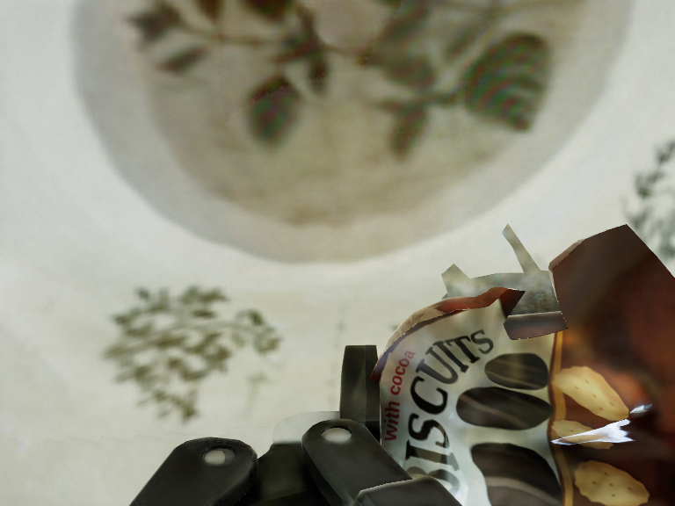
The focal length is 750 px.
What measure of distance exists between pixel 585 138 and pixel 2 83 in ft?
0.553

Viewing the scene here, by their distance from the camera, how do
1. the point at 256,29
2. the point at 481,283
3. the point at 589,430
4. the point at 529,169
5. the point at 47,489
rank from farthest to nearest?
the point at 529,169 → the point at 47,489 → the point at 256,29 → the point at 481,283 → the point at 589,430

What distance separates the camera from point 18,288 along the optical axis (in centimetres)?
20.9

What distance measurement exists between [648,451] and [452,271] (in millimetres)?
51

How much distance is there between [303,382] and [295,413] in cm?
1.1

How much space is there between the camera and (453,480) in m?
0.140

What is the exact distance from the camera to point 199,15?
18.1cm

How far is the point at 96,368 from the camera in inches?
9.03

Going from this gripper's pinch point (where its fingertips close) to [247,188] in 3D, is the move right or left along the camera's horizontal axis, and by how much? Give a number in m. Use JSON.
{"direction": "left", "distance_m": 0.064}

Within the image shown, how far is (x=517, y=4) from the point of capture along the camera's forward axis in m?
0.200

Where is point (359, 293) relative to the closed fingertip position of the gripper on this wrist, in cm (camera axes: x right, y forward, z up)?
(-3.0, 8.9, 1.3)

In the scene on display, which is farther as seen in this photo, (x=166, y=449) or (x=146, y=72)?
(x=166, y=449)

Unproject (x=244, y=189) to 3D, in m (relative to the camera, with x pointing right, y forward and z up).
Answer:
(-0.027, 0.219, 0.019)

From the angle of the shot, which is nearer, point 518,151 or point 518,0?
point 518,0

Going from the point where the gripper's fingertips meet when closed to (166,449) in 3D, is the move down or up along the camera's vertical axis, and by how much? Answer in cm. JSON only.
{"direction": "down", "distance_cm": 3.7}

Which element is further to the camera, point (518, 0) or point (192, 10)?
point (518, 0)

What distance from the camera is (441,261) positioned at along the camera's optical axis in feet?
0.847

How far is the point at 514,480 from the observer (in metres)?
0.138

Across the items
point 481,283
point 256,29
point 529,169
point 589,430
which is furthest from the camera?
point 529,169

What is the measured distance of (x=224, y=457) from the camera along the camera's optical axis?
11.5 cm

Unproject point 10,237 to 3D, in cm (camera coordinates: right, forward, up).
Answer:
(-8.8, 20.2, 0.4)

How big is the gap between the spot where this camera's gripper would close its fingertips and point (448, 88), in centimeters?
8.6

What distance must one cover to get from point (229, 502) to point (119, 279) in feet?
0.428

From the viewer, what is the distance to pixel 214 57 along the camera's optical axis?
0.189 meters

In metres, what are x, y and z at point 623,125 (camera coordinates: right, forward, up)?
(0.090, 0.235, 0.040)

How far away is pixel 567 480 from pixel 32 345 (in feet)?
0.500
